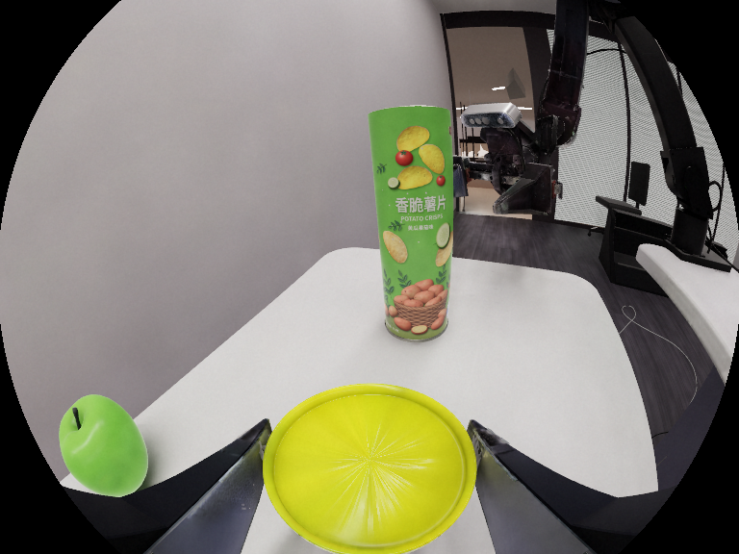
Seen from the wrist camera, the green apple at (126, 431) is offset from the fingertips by 17.0 cm left.
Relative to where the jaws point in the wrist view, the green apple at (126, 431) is 5.2 cm down.
